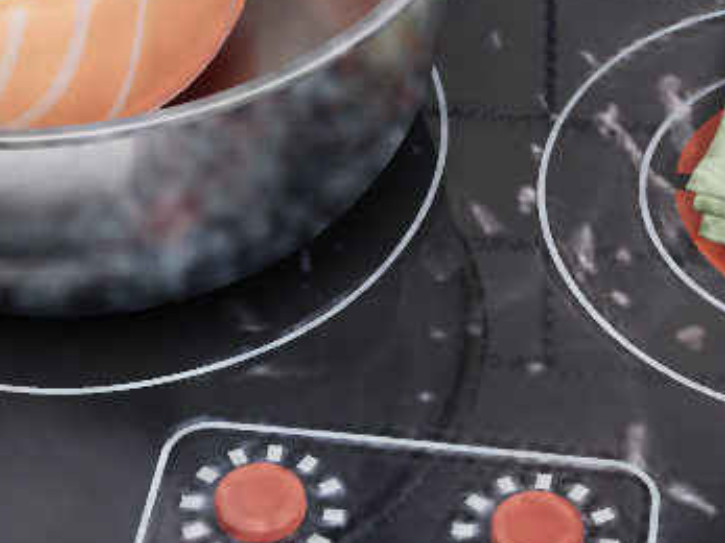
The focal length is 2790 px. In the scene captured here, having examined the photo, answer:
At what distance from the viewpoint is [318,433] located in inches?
15.01

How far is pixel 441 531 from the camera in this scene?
369mm

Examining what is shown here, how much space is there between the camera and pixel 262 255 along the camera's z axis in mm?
389

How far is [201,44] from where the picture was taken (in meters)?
0.422

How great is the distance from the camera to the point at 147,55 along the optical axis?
1.352ft

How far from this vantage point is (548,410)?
15.08 inches

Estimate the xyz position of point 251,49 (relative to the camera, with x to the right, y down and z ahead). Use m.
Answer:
(-0.017, -0.035, 0.438)

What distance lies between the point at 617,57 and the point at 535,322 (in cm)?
5.9

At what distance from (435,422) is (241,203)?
4.0 cm

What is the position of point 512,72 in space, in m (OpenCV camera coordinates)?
(0.023, -0.031, 0.433)

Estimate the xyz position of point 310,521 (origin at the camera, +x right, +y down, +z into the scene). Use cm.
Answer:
(-0.7, 3.3, 37.1)

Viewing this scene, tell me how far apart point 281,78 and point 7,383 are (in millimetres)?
65

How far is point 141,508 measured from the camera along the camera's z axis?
37.3cm

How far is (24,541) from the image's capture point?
37.0cm

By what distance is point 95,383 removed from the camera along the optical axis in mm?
389

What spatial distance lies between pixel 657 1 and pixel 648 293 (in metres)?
0.065
